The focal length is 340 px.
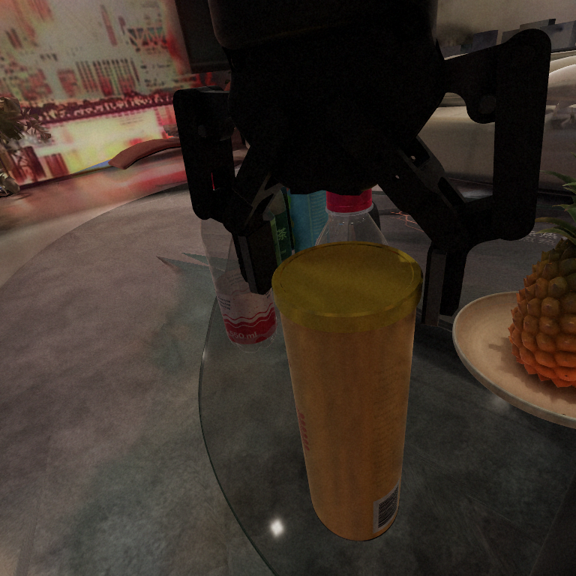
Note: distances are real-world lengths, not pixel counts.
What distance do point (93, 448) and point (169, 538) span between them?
1.028 feet

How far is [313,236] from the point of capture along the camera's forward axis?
58.4 cm

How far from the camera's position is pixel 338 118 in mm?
113

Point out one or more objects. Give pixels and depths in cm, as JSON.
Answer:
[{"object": "yellow chips can", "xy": [358, 481], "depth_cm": 19.6}]

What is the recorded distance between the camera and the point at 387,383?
159mm

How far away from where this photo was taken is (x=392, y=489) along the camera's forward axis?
215 mm

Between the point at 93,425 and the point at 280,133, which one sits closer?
the point at 280,133

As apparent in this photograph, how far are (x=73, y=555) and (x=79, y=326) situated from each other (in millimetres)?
824

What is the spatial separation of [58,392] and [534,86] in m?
1.193

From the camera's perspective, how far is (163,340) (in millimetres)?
1108

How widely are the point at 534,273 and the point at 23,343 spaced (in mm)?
1494

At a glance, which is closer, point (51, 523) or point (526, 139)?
point (526, 139)

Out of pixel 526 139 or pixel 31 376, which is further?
pixel 31 376

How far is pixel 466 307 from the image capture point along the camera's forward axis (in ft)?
1.330

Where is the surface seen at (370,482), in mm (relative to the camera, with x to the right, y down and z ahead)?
(49, 114, 198)

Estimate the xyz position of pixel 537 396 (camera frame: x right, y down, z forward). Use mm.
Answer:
(232, 101, 313)

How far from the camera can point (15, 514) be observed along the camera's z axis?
2.241ft

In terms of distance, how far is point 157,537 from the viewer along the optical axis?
612 millimetres
